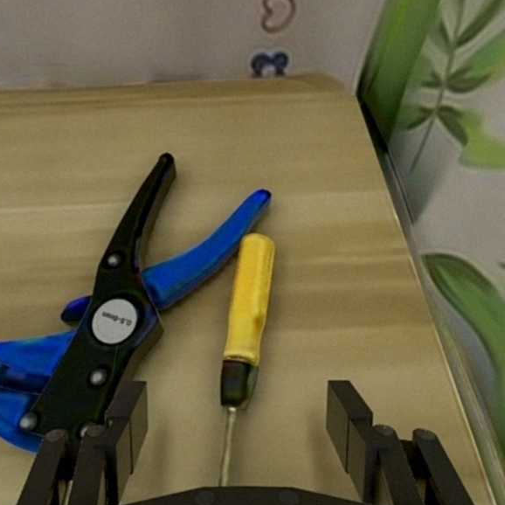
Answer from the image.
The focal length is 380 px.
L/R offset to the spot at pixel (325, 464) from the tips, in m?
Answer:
right 0.039 metres
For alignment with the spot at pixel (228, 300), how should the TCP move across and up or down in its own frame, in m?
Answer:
left 0.002 metres, then up 0.014 metres
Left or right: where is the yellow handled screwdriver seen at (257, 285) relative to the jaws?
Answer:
right
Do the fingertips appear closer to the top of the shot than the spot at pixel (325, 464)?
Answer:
yes
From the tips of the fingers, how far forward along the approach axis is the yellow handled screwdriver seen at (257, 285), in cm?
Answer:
approx. 7.0 centimetres
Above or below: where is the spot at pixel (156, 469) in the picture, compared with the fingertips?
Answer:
below
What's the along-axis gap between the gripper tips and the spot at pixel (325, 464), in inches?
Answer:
approx. 1.3 inches
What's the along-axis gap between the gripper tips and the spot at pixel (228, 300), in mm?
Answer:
approx. 84 millimetres
